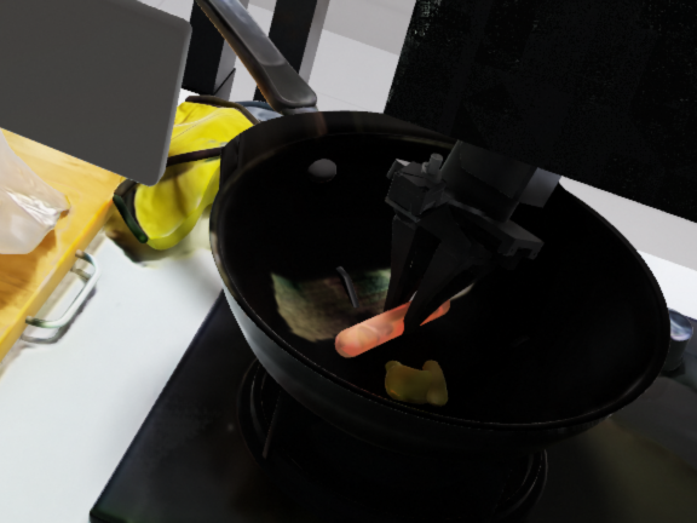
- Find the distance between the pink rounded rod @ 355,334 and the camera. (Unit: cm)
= 100.3
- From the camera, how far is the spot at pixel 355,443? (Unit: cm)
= 103.4
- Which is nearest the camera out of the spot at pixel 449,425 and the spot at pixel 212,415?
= spot at pixel 449,425
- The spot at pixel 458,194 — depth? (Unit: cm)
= 101.2
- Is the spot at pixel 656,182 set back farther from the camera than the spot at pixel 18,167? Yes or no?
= No.
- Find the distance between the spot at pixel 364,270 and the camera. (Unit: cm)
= 113.2
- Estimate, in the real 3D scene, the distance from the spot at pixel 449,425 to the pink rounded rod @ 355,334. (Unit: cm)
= 12.8
